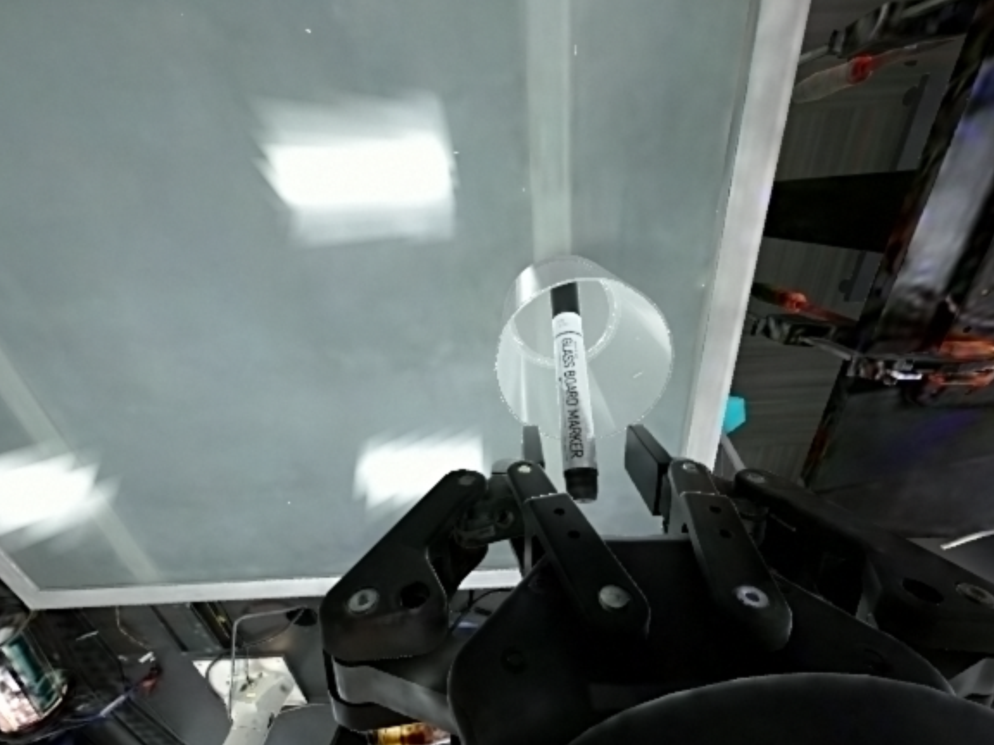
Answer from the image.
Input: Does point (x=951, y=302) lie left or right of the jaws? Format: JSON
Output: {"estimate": "right"}
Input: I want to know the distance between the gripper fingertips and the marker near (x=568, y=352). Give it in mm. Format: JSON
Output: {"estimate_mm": 47}
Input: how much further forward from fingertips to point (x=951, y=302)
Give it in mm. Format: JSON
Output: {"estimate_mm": 104}
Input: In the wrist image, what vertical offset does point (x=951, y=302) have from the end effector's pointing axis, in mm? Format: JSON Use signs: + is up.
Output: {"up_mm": 55}
